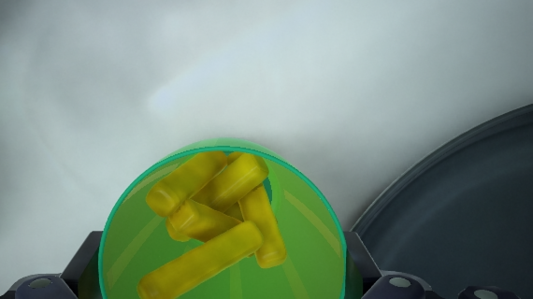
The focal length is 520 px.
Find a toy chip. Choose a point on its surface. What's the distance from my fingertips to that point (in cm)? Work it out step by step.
Where the fingertips would meet: pixel (224, 249), depth ~ 18.4 cm
Toy chip: pixel (204, 163), depth ~ 20.9 cm
Ahead = object depth - fingertip depth = 20.9 - 18.4 = 2.5 cm
Right of the fingertips ~ -0.9 cm
Down from the fingertips ~ -2.9 cm
Total distance = sqrt(ahead**2 + right**2 + down**2) = sqrt(2.5**2 + (-0.9)**2 + (-2.9)**2) = 3.9 cm
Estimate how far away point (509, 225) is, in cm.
23.3
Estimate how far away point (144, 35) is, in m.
0.224
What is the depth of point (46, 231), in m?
0.240
